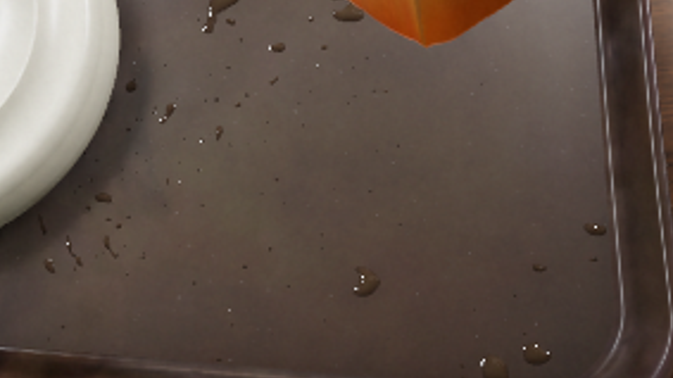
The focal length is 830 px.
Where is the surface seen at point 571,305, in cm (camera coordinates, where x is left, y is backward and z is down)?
(-8.4, -31.4, 4.2)

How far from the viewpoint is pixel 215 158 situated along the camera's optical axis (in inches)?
13.11

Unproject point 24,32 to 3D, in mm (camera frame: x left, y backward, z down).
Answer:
(125, -317, -63)

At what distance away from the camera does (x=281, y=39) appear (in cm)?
35.0

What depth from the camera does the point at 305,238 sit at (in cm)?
32.2

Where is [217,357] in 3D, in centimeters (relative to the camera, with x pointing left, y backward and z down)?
(4.5, -30.8, 6.2)

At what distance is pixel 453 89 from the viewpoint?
1.121 ft

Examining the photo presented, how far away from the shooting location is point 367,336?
31.0 cm

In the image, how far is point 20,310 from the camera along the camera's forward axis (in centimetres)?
31.3

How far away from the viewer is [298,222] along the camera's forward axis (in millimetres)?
324

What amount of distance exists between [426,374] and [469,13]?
6.98 inches

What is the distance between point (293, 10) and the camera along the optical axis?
35.5cm

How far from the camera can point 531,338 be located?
31.0 cm
